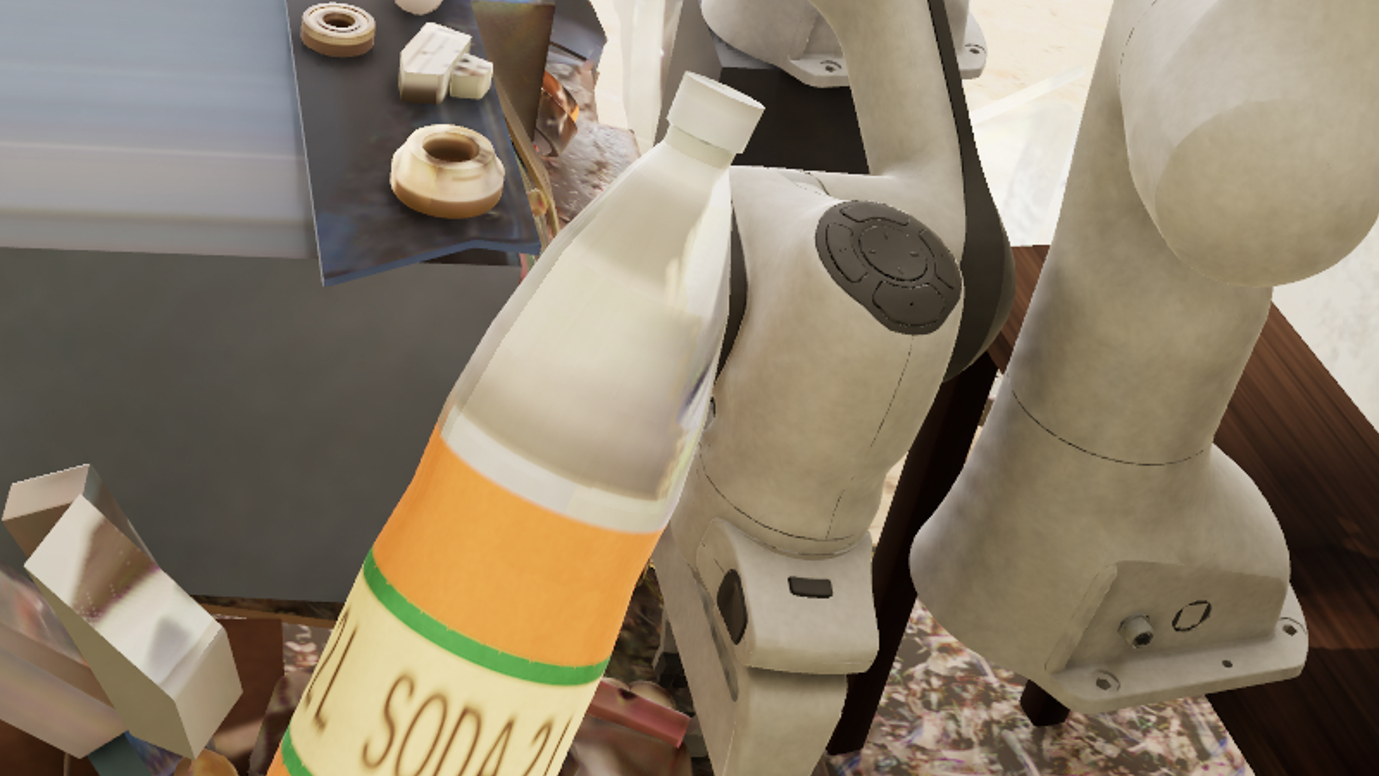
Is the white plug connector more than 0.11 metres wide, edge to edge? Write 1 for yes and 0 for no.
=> 0
